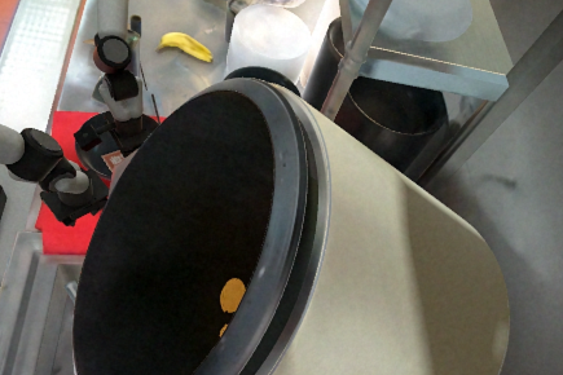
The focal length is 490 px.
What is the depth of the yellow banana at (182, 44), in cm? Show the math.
Real size ≈ 13.3 cm
Edge pixels: (159, 40), (208, 49)
Apparent size = √((208 − 159)² + (49 − 40)²) = 50 px
Distance = focal length × real size ÷ apparent size = 490 × 13.3 ÷ 50 = 130.3 cm
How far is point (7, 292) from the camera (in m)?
0.93
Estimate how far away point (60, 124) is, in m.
1.15
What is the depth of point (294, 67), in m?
1.27
